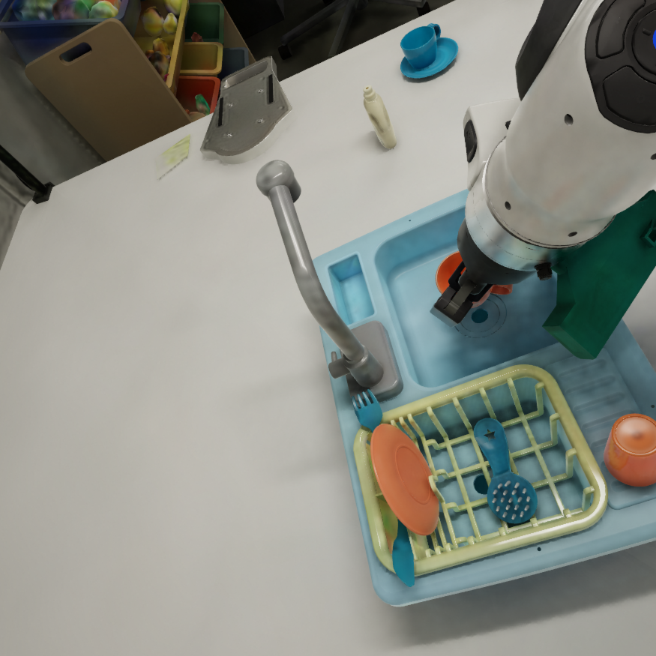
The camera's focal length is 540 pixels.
For my depth test, please say which of the blue saucer at (446, 48) and the orange cup at (635, 465) is the farther object.
blue saucer
How much farther from the camera is the blue cup at (420, 50) than the orange plate at (397, 456), in millimetres? Digits only.
419
Quick one: depth of the grey toy faucet at (359, 366), in millimetres? Digits only.
481
Which of the yellow dish drying rack at (534, 529) and the spot at pixel (289, 304) is the camera farther from?
spot at pixel (289, 304)
If I'm looking through this camera, how far away is the spot at pixel (556, 480), in millimetres? Digits only.
465
Which of the spot at pixel (623, 161) and the spot at pixel (276, 342) is at the front, depth-wise?
spot at pixel (623, 161)
Who is nearer to the camera, the spot at pixel (181, 223) or the spot at pixel (217, 638)?
spot at pixel (217, 638)
Estimate the distance that separates the spot at pixel (217, 638) and the yellow dish drying rack at (534, 529). Answer in millimetres. Digits only.
361
